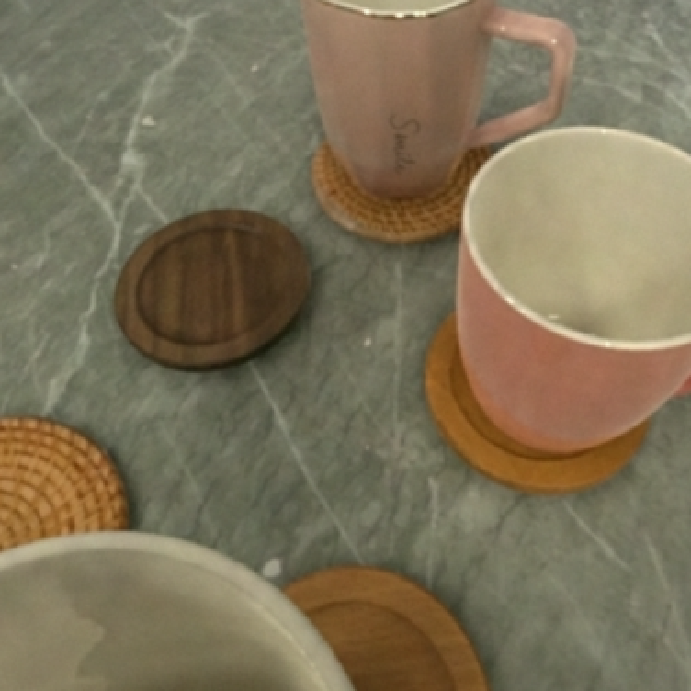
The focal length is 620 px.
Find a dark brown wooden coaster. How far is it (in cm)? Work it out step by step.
Position in the image: (219, 305)
Edges: (125, 334), (301, 246)
Span in the image = √((301 - 125)² + (334 - 246)²) = 197 px
Actual span ≈ 8.9 cm
Depth = focal length · actual span / span in the image = 620 · 8.9 / 197 = 28.0 cm
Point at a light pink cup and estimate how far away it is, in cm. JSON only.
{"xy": [408, 24], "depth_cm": 23.0}
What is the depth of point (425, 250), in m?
0.313
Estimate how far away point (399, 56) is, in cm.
24.1
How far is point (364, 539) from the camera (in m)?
0.231
